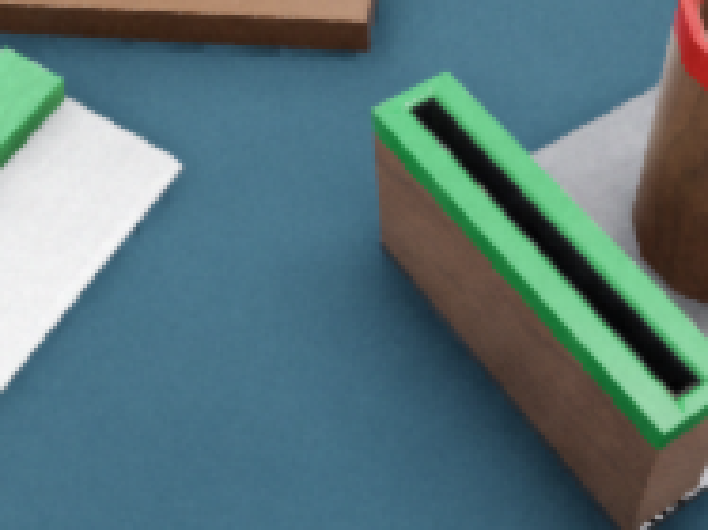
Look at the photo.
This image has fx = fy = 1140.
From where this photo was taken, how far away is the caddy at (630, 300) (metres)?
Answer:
About 0.26 metres
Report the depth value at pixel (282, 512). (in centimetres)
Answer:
About 30 centimetres
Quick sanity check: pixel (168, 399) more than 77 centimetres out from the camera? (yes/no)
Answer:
No
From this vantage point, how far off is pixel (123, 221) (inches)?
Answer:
About 14 inches
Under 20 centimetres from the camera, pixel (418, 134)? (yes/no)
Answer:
No
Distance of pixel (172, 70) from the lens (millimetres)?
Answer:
About 395 millimetres
